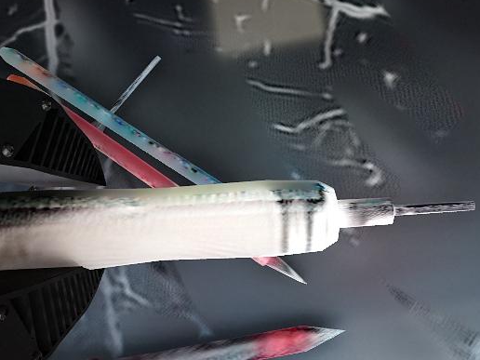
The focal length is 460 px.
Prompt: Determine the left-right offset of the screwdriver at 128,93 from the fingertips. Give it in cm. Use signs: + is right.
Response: +0.3

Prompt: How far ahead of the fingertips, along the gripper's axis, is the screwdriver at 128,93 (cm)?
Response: 3.6

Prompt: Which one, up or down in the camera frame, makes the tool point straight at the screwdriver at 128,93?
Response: up

